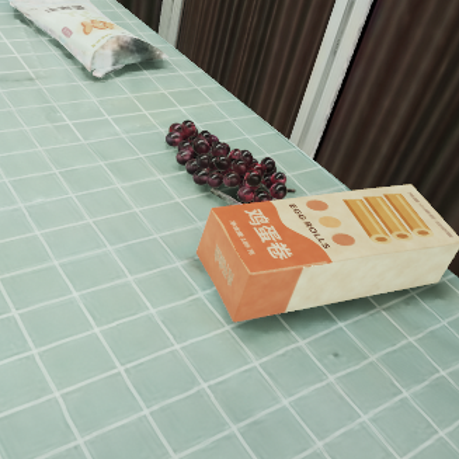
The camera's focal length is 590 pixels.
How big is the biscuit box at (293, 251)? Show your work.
Physical size ≈ 22.7 cm
Endpoints: (204, 268), (446, 222)
Size in the image = √((446 − 204)² + (268 − 222)²) = 246 px
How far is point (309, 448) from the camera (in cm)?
40.2
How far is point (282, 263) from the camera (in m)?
0.451
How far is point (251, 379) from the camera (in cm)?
43.4
